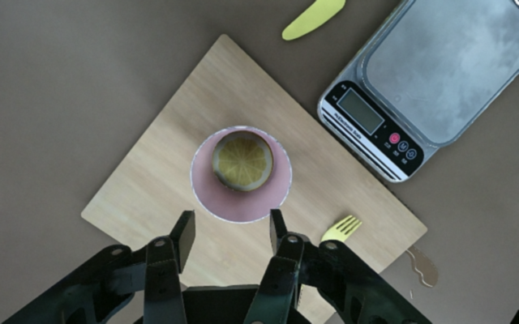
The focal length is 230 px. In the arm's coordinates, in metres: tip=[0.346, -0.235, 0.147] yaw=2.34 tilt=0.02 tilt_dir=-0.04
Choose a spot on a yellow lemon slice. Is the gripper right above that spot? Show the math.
Yellow lemon slice: pixel (242, 156)
Spot straight below the gripper: (238, 196)
Offset right in the image ≈ 0.004 m
Offset up in the image ≈ 0.036 m
Image right, in the arm's axes = (cos(yaw), sin(yaw)) = (cos(2.34), sin(2.34)) = (-0.696, 0.718)
Image up, in the arm's axes = (-sin(yaw), cos(yaw)) = (-0.718, -0.696)
Move = offset right · image right + offset up · image up = 0.004 · (-0.696, 0.718) + 0.036 · (-0.718, -0.696) = (-0.029, -0.022) m
Goal = tip + move = (0.346, -0.235) + (-0.029, -0.022) = (0.317, -0.257) m
Distance to move = √((-0.029)² + (-0.022)²) = 0.036 m
Lined up (within 0.02 m)? 0.036 ≥ 0.02, so no
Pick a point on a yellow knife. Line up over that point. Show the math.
Yellow knife: pixel (305, 20)
Spot straight below the gripper: (238, 196)
Offset right in the image ≈ 0.070 m
Offset up in the image ≈ 0.167 m
Image right, in the arm's axes = (cos(yaw), sin(yaw)) = (cos(2.34), sin(2.34)) = (-0.696, 0.718)
Image up, in the arm's axes = (-sin(yaw), cos(yaw)) = (-0.718, -0.696)
Move = offset right · image right + offset up · image up = 0.070 · (-0.696, 0.718) + 0.167 · (-0.718, -0.696) = (-0.169, -0.066) m
Goal = tip + move = (0.346, -0.235) + (-0.169, -0.066) = (0.177, -0.301) m
Distance to move = √((-0.169)² + (-0.066)²) = 0.181 m
Lined up to begin with (within 0.02 m)? 0.181 ≥ 0.02, so no
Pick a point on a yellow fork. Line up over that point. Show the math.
Yellow fork: pixel (332, 236)
Spot straight below the gripper: (238, 196)
Offset right in the image ≈ 0.110 m
Offset up in the image ≈ -0.072 m
Image right, in the arm's axes = (cos(yaw), sin(yaw)) = (cos(2.34), sin(2.34)) = (-0.696, 0.718)
Image up, in the arm's axes = (-sin(yaw), cos(yaw)) = (-0.718, -0.696)
Move = offset right · image right + offset up · image up = 0.110 · (-0.696, 0.718) + (-0.072) · (-0.718, -0.696) = (-0.025, 0.129) m
Goal = tip + move = (0.346, -0.235) + (-0.025, 0.129) = (0.321, -0.106) m
Distance to move = √((-0.025)² + 0.129²) = 0.131 m
Lined up to begin with (within 0.02 m)? 0.131 ≥ 0.02, so no
